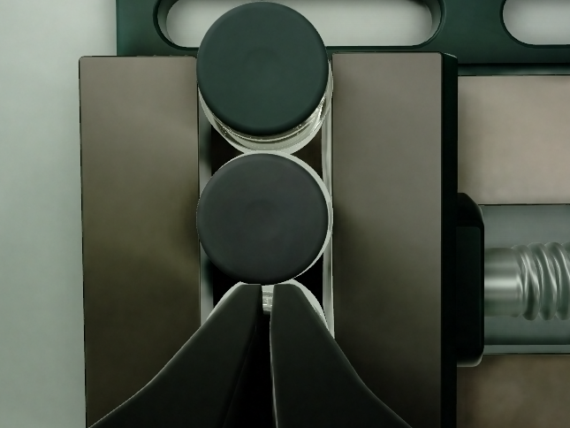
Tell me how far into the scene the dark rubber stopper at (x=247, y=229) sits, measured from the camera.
approximately 104 millimetres
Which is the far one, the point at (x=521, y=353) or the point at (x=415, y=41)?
the point at (x=415, y=41)
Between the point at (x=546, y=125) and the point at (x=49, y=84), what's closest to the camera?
the point at (x=546, y=125)
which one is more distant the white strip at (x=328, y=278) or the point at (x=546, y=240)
the point at (x=546, y=240)
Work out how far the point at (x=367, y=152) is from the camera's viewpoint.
approximately 119 millimetres
